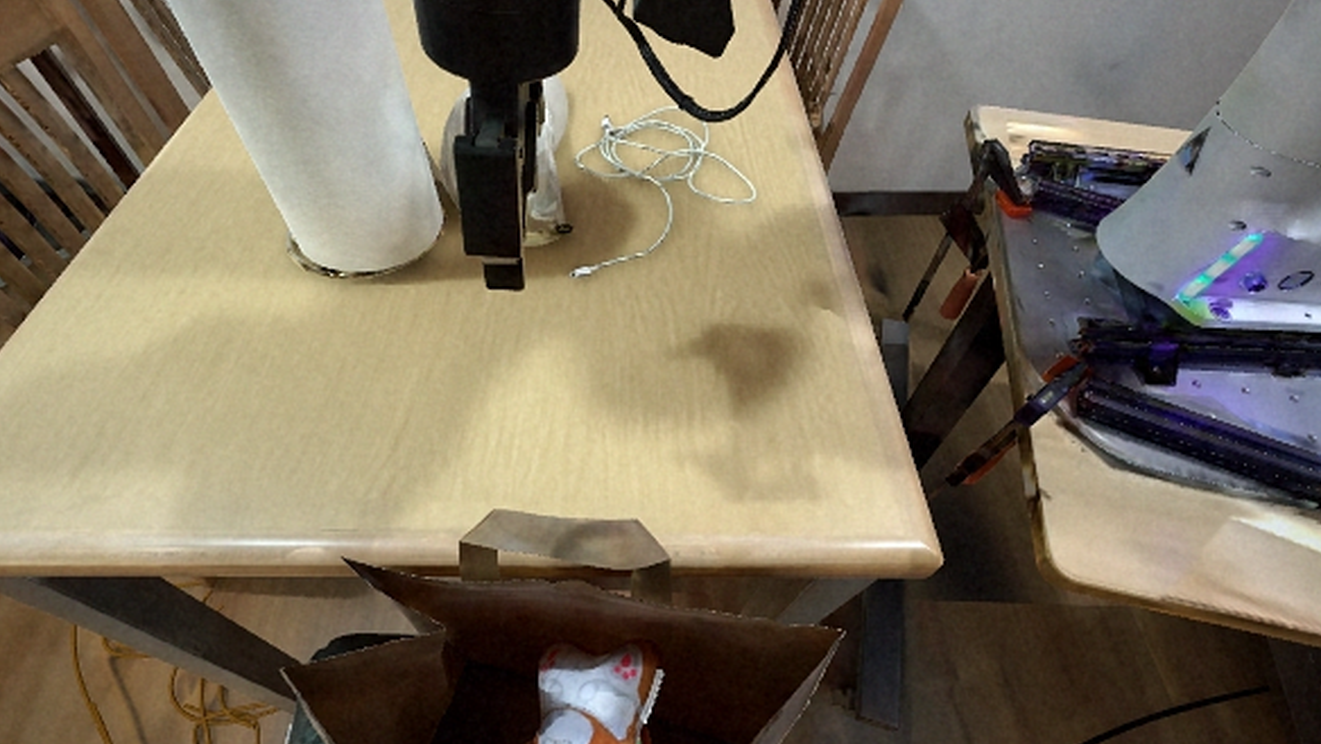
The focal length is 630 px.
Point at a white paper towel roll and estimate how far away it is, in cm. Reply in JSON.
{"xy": [349, 197], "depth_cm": 52.0}
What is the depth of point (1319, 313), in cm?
56.3
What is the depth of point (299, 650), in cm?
109.9
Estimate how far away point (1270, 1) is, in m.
1.430
